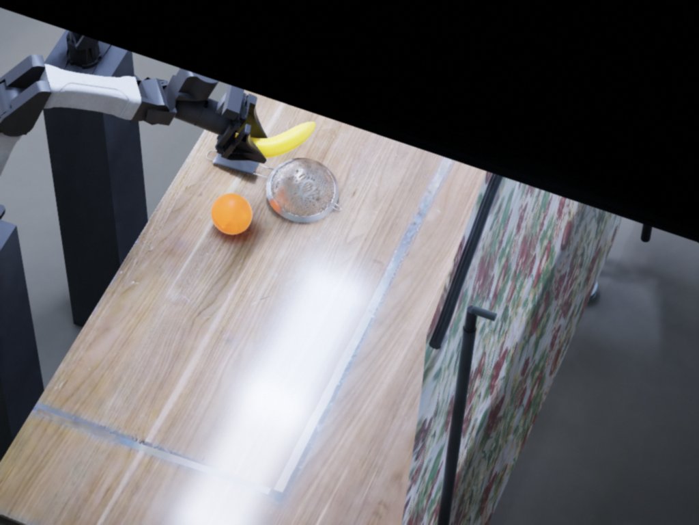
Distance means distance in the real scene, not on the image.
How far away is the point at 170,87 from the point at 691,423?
1.615 m

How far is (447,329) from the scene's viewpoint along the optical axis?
10.720ft

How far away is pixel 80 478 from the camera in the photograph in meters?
4.098

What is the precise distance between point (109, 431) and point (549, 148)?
1831 mm

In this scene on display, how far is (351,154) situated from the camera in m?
4.546

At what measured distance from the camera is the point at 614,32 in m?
2.596

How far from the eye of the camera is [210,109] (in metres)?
4.257

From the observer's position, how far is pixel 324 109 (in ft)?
8.453

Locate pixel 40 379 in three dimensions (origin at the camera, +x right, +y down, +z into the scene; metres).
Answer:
(-0.641, 0.243, 4.843)

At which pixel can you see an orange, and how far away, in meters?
[227, 219], 4.373 meters

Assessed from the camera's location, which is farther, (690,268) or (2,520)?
(690,268)

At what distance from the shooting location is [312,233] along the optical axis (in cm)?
442.8

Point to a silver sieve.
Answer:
(244,166)

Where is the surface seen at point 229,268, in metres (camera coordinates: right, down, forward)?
(-0.225, 0.011, 4.377)

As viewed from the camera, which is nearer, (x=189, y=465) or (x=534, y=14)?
(x=534, y=14)

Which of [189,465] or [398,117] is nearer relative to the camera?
[398,117]

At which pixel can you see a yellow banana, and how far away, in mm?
[284,140], 4340 mm

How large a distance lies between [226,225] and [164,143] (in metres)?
1.344

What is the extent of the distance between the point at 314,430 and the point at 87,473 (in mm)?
409

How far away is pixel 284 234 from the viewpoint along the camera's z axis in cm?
442.7
